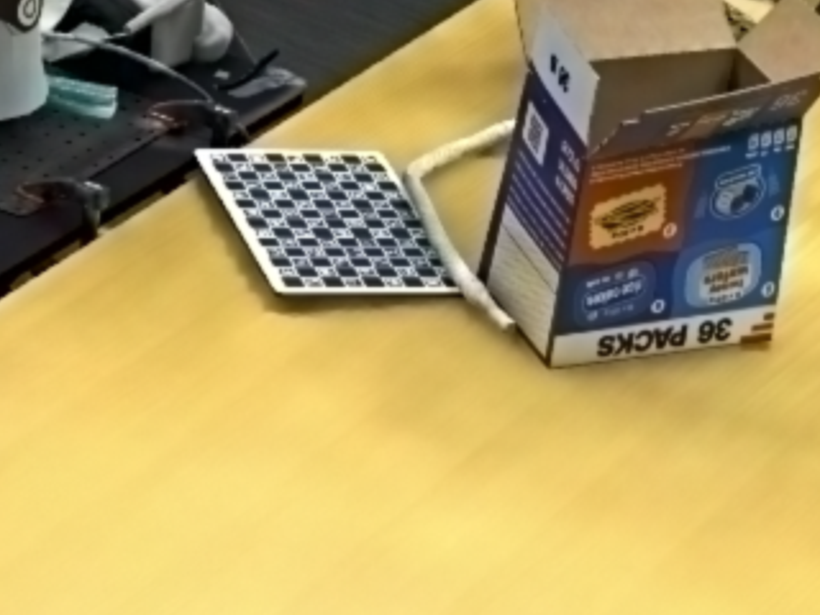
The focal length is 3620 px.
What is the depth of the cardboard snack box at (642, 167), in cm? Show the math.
Real size ~ 26.3 cm
Edges: (507, 152), (793, 184)
Apparent size = sqrt((793 - 507)**2 + (184 - 152)**2) = 288 px
Distance from the camera = focal length * real size / apparent size = 3620 * 26.3 / 288 = 330.6 cm
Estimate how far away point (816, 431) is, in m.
3.271
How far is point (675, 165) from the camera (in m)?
3.245
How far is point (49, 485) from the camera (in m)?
3.074
